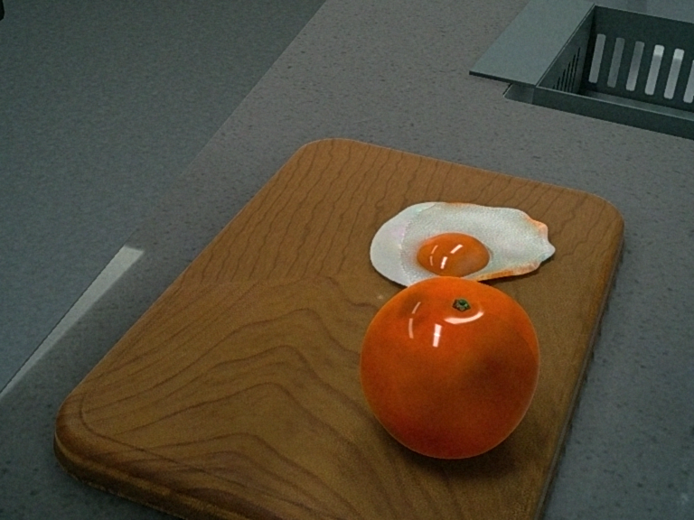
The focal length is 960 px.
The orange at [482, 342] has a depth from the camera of 37.3 centimetres.
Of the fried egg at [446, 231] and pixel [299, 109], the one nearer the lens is the fried egg at [446, 231].
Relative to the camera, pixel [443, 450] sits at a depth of 38.8 centimetres.
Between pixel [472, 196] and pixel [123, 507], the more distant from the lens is pixel [472, 196].
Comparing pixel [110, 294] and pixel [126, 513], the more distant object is pixel [110, 294].
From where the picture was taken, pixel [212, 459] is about 40.8 centimetres away.
